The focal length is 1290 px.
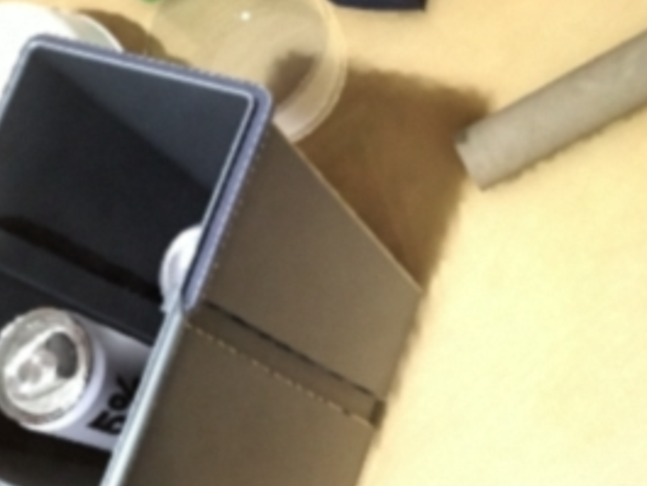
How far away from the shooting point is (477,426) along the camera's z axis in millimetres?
888

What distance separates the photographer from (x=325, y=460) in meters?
0.830

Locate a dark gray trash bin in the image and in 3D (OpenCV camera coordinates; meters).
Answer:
(316, 282), at (-0.004, 0.022, 0.736)

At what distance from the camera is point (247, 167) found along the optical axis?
0.600 meters

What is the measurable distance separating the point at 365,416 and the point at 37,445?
243 mm

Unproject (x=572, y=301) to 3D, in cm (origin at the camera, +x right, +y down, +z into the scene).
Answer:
(17.1, 4.0, 88.9)

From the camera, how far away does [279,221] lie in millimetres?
667

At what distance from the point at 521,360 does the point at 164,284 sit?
30.5 centimetres

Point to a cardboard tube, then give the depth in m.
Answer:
(589, 111), 0.880 m

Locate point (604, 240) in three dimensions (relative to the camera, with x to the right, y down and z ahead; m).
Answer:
(0.194, -0.002, 0.893)

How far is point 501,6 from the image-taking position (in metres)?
0.969

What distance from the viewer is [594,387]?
34.17 inches

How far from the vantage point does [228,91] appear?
0.610m

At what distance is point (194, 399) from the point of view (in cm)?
63.3

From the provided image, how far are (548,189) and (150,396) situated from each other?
1.400 ft
